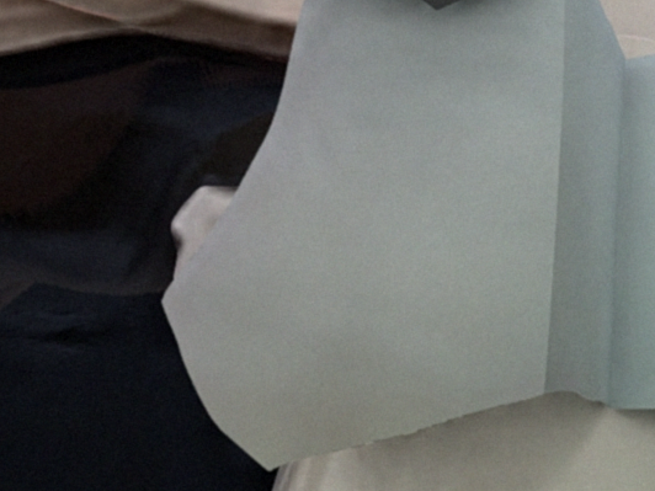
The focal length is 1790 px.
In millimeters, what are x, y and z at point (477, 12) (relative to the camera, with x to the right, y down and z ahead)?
(26, -40, 310)

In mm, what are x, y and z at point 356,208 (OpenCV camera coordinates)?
(5, -6, 312)

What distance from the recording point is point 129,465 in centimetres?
38.8

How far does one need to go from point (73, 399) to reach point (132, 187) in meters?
0.068

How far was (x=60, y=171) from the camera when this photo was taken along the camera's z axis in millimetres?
453

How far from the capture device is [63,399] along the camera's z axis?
40.1 cm

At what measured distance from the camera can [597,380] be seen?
34.5 centimetres

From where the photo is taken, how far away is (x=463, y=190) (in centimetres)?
30.8

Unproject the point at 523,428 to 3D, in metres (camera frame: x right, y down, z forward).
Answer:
(0.037, 0.035, 0.349)

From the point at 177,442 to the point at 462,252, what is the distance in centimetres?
11.0

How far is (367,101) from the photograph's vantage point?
0.315m

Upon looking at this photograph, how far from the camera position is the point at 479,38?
0.310m

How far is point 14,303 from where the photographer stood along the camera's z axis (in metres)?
0.422

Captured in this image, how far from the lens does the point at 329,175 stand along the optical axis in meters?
0.315
